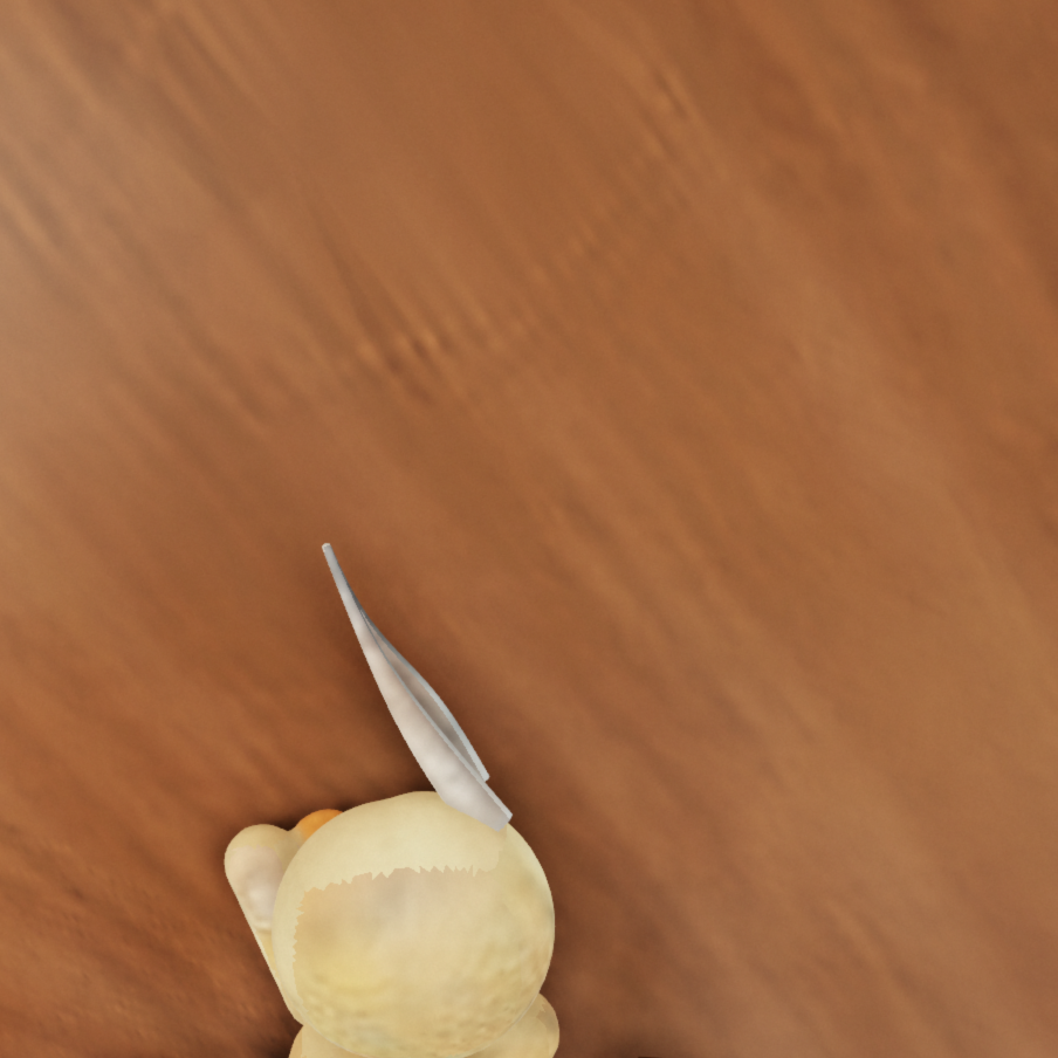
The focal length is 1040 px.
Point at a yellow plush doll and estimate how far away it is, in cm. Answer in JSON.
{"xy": [400, 1030], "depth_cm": 11.0}
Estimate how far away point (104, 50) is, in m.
0.12
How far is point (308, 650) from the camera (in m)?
0.13
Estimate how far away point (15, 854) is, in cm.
13.8
